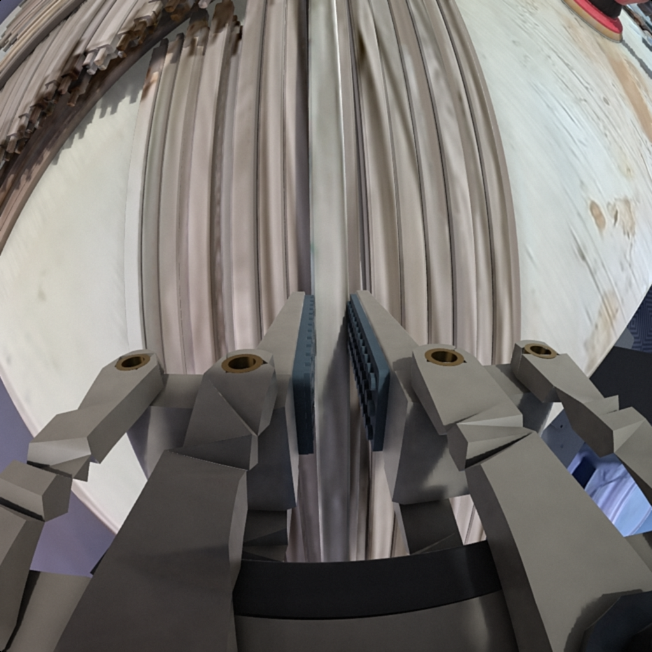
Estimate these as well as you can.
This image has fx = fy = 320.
Query: Is the target, the wooden stick located at x=430, y=44, left or right of where the fingers are? Tell me briefly.
Result: Right, as far as I can tell.
Query: The wooden stick located at x=430, y=44: how far in front of the fingers, along the direction the hand points? Answer in a sentence.
Result: The wooden stick located at x=430, y=44 is 72 mm ahead.
Query: Relative to the claw's center line in the wrist camera, how far up or down is the wooden stick located at x=430, y=44? Answer in a sentence.
Result: Nudge it 144 mm up.
